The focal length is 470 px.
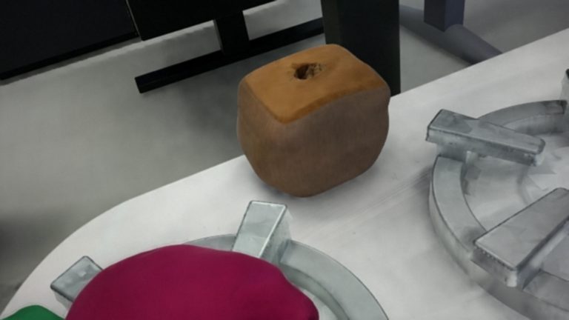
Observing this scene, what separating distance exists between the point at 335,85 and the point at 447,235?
0.078 m

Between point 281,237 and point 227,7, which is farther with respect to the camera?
point 227,7

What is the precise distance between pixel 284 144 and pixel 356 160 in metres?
0.036

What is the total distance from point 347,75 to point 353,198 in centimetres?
5.8

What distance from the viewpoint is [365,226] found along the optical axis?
0.689 feet

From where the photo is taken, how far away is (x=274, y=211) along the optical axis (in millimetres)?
189

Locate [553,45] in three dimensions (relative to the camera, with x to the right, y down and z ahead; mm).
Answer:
(174, -74, 305)

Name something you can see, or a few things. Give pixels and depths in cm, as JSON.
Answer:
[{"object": "orange brown block", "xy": [324, 144], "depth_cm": 20.1}]

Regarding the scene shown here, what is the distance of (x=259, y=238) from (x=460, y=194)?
0.088 m

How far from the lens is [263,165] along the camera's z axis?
0.702 ft

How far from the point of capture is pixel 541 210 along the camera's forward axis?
169mm

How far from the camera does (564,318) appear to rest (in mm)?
154

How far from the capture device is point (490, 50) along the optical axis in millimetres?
1120

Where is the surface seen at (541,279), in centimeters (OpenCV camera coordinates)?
(8.9, 4.1, 16.2)

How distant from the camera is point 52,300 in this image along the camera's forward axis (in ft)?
0.675

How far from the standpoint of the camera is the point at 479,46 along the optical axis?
1.136 m

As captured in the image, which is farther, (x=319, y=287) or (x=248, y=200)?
(x=248, y=200)

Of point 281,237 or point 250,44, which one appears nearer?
point 281,237
